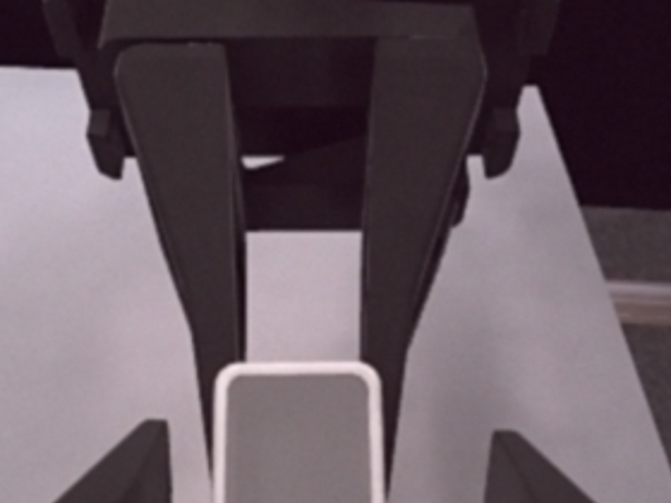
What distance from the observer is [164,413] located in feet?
1.111

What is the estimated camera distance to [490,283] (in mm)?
410

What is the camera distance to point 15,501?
304mm

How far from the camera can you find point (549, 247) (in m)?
0.435

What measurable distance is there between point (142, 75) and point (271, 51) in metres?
0.024

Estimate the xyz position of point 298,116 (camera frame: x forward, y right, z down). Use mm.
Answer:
(215, -9, -33)

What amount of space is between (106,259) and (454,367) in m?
0.166

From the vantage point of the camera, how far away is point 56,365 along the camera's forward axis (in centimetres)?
35.8

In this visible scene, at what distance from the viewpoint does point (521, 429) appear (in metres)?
0.338

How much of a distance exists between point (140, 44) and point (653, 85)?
57.83 inches

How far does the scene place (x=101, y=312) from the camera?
15.18 inches

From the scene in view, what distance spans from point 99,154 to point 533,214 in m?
0.290

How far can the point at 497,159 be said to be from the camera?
0.720 ft

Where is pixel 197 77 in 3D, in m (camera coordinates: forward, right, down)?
(0.158, -0.025, -0.031)
